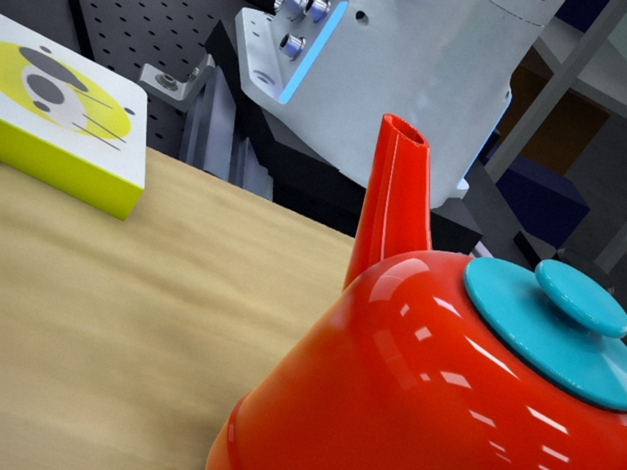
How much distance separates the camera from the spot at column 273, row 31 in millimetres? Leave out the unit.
1035
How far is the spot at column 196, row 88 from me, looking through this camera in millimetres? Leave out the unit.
1019
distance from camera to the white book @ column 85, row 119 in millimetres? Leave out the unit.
505
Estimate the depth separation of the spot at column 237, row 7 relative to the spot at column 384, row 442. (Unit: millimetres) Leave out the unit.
1017
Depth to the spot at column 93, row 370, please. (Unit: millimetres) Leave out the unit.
403
